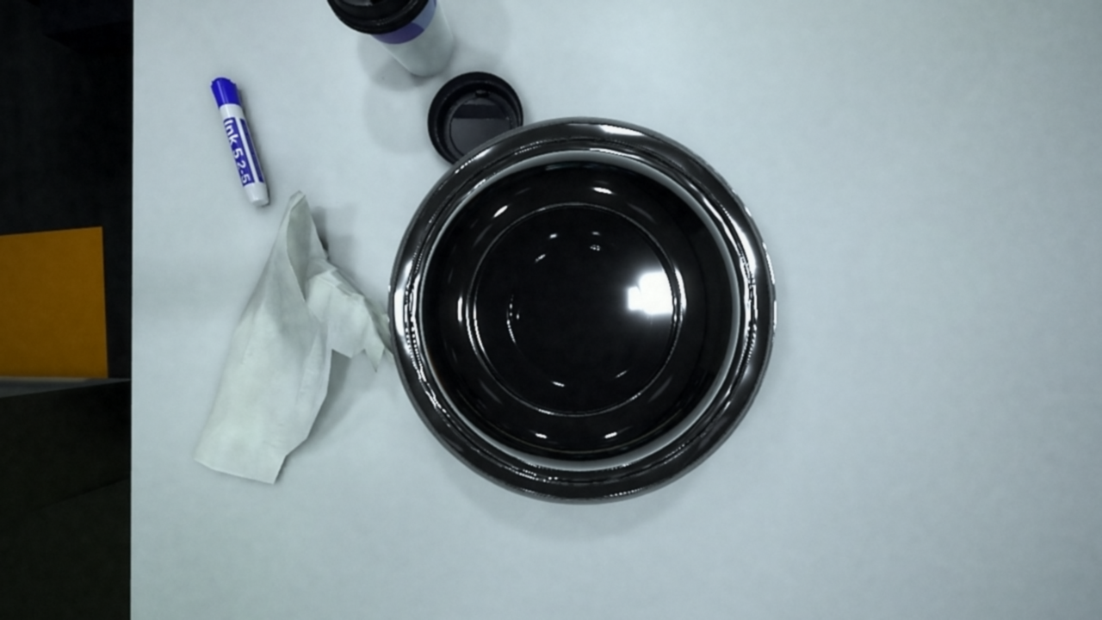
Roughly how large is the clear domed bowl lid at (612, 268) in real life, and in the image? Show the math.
Physical size ≈ 25.4 cm
Edge pixels: (465, 465), (698, 155)
Size in the image = √((698 − 465)² + (465 − 155)²) = 388 px
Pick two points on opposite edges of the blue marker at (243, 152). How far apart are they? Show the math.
Physical size ≈ 9.4 cm
Edge pixels: (228, 104), (260, 205)
Size in the image = √((260 − 228)² + (205 − 104)²) = 106 px
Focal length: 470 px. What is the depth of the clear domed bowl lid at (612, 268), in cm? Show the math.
Distance from the camera = focal length × physical size / size in the image = 470 × 25.4 / 388 = 30.8 cm
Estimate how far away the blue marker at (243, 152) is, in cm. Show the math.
Distance from the camera = focal length × physical size / size in the image = 470 × 9.4 / 106 = 41.7 cm
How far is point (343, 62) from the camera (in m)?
0.43
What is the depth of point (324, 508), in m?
0.42
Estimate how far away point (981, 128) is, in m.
0.37
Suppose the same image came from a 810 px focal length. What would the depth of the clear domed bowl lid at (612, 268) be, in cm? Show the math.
Distance from the camera = focal length × physical size / size in the image = 810 × 25.4 / 388 = 53.0 cm
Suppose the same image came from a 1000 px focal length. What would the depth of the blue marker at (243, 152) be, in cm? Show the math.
Distance from the camera = focal length × physical size / size in the image = 1000 × 9.4 / 106 = 88.7 cm
